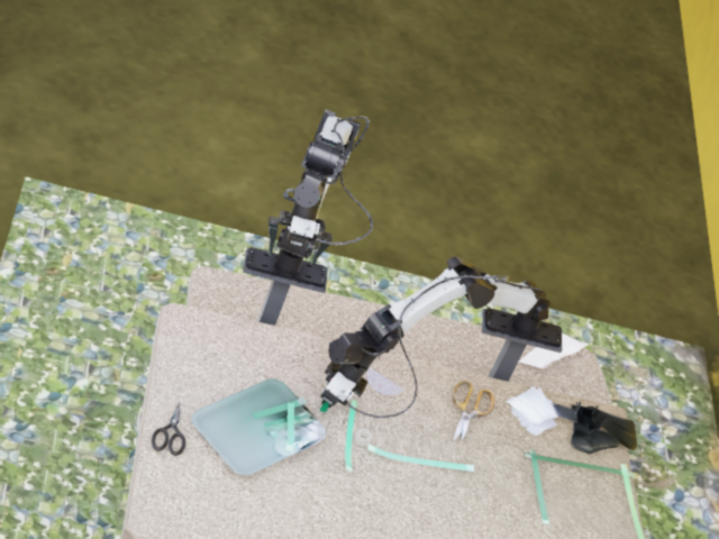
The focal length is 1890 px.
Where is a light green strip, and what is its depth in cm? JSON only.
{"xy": [472, 468], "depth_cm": 448.2}
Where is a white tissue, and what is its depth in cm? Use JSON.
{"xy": [537, 421], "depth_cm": 465.3}
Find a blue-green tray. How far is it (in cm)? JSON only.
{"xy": [238, 421], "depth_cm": 439.2}
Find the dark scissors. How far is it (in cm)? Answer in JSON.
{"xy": [174, 418], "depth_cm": 433.7}
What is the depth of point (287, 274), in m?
4.644
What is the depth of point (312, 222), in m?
4.170
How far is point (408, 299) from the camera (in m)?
4.391
